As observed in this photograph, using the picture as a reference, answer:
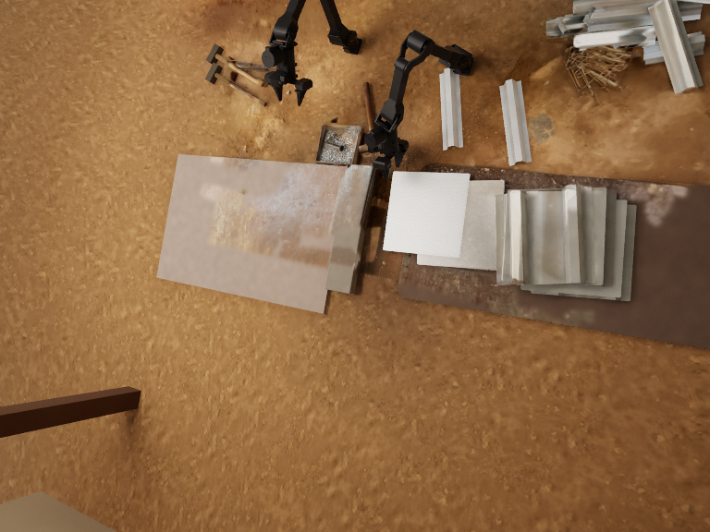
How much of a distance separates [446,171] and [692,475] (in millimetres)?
1266

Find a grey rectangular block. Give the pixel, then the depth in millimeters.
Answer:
(343, 272), 2025 millimeters

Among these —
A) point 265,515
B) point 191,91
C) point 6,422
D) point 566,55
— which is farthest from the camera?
point 191,91

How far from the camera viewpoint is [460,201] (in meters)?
1.873

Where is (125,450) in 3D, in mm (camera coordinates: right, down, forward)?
(-1138, 913, 2499)

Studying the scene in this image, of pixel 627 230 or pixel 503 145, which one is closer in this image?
pixel 627 230

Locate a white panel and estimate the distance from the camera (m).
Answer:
(434, 202), 1.914 m

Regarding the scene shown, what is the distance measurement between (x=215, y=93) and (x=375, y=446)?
70.17 inches

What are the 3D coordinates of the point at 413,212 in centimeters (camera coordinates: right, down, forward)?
(22.6, -20.5, 194.6)

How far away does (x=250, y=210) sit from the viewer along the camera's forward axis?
228.4 centimetres

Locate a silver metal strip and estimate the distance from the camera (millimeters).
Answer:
(625,36), 1681 millimeters

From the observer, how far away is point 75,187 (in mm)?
2818

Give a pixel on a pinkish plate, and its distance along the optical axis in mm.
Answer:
[276, 247], 2207 mm

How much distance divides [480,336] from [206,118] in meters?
1.653

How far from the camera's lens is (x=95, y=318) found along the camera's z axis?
2.664m

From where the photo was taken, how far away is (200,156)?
2.434 metres

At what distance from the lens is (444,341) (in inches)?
74.13

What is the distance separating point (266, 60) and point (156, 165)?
1114mm

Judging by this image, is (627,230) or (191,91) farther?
(191,91)

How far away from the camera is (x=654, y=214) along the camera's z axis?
1.623 m

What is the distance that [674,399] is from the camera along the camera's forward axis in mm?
1568
